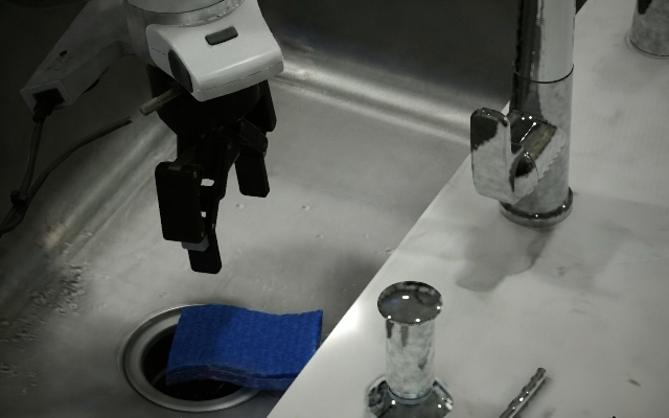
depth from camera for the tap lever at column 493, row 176 Roughly 1.61 m from the viewpoint.
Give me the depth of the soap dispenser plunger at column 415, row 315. About 1.51 m from the camera.
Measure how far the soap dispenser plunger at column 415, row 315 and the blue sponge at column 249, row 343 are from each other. That's roughly 0.45 m.
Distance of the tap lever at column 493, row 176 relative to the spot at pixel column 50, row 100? Straight line: 0.33 m.
